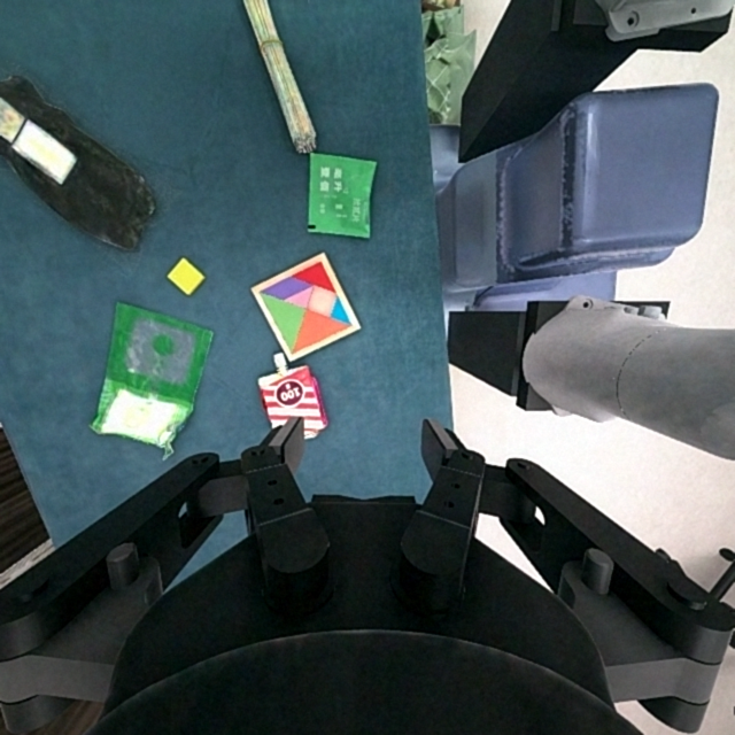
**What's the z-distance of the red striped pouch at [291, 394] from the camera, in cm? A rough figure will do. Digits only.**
41

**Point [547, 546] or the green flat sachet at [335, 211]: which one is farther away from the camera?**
green flat sachet at [335, 211]

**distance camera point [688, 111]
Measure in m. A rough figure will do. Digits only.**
0.36

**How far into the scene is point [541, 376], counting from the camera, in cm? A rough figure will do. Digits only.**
40

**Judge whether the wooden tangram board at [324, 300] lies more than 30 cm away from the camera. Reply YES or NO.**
YES

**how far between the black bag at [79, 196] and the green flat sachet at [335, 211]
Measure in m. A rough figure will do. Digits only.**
0.32

